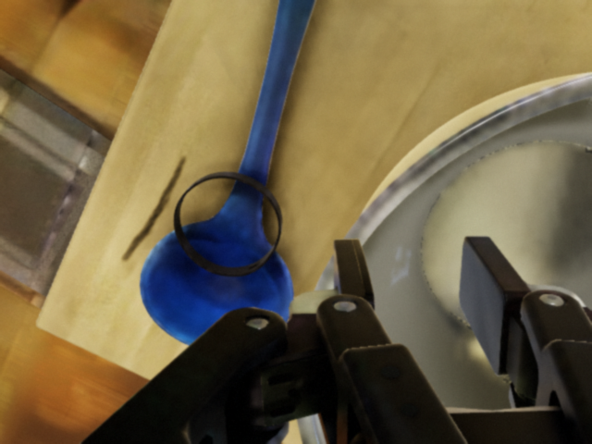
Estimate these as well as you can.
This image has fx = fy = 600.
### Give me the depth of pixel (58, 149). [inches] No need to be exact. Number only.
53

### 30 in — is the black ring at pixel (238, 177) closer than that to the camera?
yes

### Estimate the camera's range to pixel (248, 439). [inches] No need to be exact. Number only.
5

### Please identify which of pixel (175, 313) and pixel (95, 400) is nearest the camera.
pixel (175, 313)

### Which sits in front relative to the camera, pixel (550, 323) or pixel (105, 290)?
pixel (550, 323)

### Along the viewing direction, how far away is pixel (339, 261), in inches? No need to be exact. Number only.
6

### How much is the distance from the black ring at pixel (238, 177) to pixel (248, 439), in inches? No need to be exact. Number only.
9

